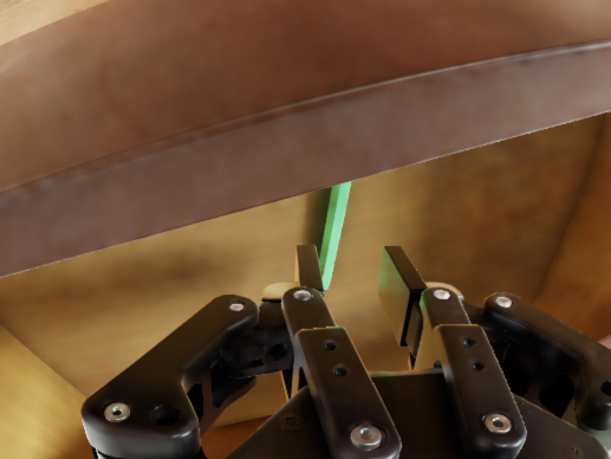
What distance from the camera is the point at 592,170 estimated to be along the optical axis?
0.219 m

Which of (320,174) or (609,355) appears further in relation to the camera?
(609,355)

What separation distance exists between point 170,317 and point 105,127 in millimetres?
170

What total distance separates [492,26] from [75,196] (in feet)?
0.257

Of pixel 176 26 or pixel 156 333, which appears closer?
pixel 176 26

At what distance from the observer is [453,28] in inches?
2.89

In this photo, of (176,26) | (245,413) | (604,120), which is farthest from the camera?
(245,413)

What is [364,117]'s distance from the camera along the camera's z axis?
67 millimetres

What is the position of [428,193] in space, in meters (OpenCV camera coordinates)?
(0.056, -0.016, 0.201)

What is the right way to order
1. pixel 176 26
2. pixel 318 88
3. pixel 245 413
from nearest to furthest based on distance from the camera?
pixel 318 88 → pixel 176 26 → pixel 245 413

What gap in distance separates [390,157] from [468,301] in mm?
241

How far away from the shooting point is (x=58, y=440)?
214 mm

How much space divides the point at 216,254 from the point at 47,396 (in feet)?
0.467

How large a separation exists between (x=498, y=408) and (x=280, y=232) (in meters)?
0.132

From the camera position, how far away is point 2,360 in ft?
0.617

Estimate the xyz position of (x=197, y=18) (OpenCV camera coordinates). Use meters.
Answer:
(-0.024, -0.049, 0.094)

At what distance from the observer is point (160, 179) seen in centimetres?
6.5

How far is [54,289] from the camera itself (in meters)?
0.186

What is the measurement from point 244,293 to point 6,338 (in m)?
0.132

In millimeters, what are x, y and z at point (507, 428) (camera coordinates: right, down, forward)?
(38, 36, 72)

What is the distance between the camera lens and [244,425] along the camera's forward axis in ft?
1.124

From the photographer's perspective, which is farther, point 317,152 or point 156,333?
point 156,333

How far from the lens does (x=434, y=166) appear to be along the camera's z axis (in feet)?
0.620
